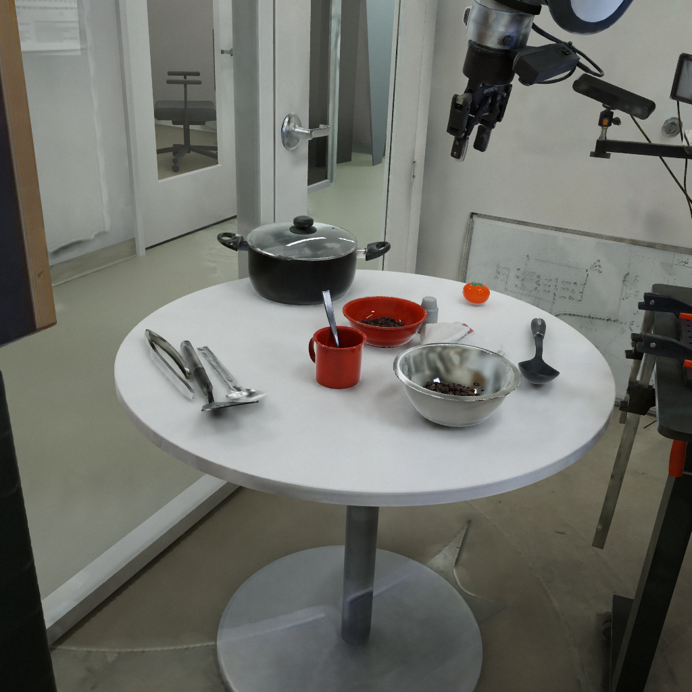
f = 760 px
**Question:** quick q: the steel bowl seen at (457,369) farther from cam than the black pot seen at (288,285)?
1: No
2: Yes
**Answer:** 1

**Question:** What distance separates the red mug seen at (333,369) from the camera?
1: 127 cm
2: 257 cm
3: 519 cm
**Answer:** 1

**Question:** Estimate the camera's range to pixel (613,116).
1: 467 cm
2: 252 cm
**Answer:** 2

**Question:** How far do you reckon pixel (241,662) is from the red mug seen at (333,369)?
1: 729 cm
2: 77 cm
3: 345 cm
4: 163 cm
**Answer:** 2

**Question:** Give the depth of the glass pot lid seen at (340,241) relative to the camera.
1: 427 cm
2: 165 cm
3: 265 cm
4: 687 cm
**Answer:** 2

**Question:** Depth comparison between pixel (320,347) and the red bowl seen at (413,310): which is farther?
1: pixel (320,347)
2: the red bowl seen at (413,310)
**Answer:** 2

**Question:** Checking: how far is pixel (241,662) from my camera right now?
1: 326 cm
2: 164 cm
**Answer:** 2

